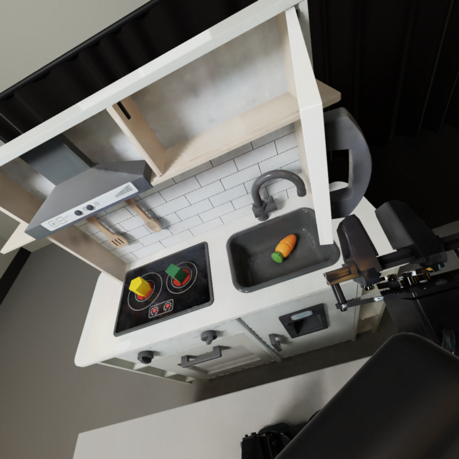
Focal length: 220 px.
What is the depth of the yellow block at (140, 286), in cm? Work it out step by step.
Real span: about 5.3 cm
Endpoints: (131, 280), (148, 292)
Span in pixels = sqrt((148 - 131)^2 + (292 - 280)^2) = 21 px
Depth = focal length * real span / span in pixels = 220 * 5.3 / 21 = 55.5 cm
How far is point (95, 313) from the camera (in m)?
0.617
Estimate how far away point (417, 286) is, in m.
0.145
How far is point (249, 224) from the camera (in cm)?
61.0
